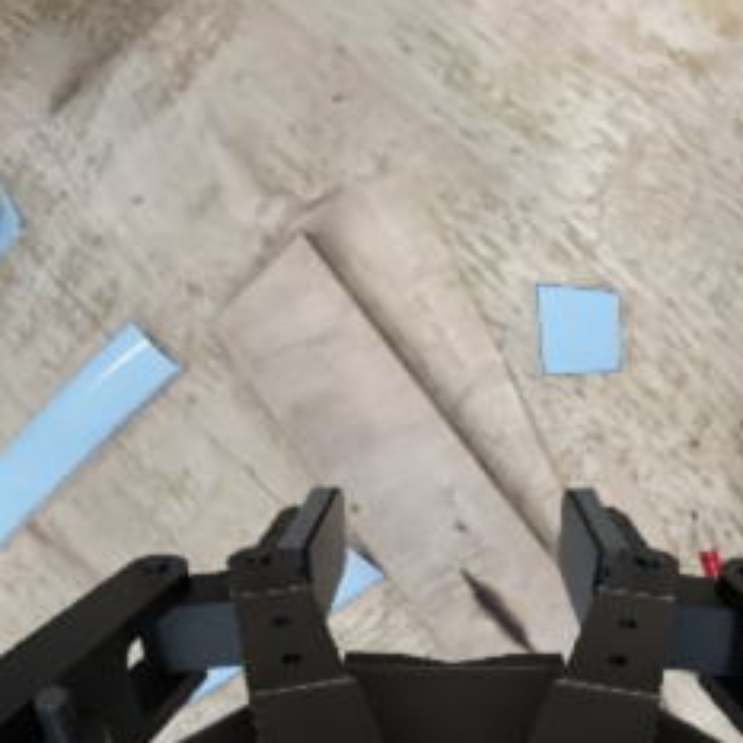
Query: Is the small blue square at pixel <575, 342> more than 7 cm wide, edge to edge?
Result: no
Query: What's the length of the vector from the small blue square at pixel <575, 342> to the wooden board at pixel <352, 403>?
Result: approximately 10.2 cm
